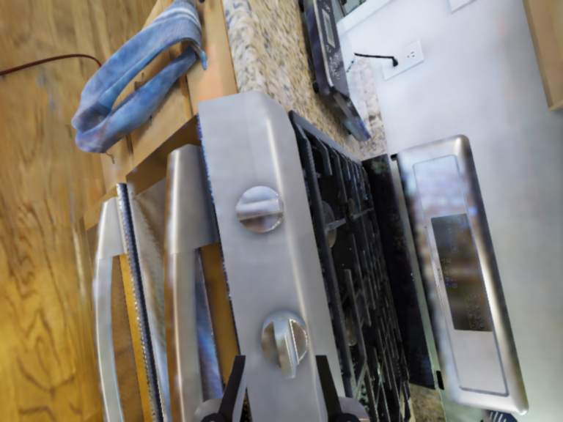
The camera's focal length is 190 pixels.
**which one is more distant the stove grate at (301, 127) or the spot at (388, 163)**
The spot at (388, 163) is the more distant one.

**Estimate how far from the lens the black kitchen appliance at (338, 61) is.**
I'd say 15.1 inches.

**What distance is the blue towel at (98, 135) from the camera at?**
17.6 inches from the camera.

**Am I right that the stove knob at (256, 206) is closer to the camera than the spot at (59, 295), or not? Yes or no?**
Yes.

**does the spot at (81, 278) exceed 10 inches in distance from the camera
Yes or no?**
Yes.

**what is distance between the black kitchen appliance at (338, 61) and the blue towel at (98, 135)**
roughly 22.5 inches

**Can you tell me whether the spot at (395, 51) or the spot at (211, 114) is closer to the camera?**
The spot at (211, 114) is in front.

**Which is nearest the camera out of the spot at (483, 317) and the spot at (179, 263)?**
Going with the spot at (179, 263).

